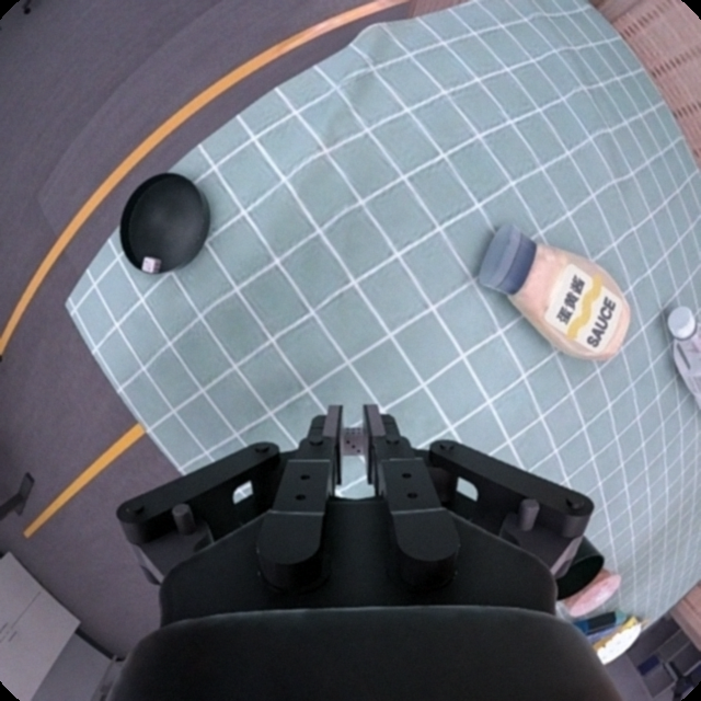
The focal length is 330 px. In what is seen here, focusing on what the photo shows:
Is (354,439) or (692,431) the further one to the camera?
(692,431)

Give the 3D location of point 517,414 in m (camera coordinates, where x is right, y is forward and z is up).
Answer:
(0.149, 0.267, -0.057)

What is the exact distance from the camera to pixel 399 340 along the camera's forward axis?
0.253 meters

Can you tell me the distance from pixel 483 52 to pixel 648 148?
0.690 feet

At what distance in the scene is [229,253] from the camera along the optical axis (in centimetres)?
23.9

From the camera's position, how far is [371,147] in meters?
0.221

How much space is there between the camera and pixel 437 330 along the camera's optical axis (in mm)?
251

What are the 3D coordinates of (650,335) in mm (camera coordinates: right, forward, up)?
(317, 251, 16)

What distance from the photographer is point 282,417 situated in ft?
0.876

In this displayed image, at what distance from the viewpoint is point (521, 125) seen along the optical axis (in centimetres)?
21.3

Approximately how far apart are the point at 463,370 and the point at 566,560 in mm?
201

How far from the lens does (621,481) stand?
0.945 feet

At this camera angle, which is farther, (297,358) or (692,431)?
(692,431)

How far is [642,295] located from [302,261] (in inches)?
13.06

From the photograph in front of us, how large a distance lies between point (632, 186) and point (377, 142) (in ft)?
0.860

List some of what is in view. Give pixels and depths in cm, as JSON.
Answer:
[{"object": "blue long package", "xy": [592, 631], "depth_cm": 32.2}, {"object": "beige sauce bottle", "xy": [553, 283], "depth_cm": 20.5}, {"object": "black round dice tray", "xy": [158, 208], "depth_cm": 22.6}]

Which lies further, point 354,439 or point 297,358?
point 297,358

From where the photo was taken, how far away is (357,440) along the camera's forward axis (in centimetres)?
15.3
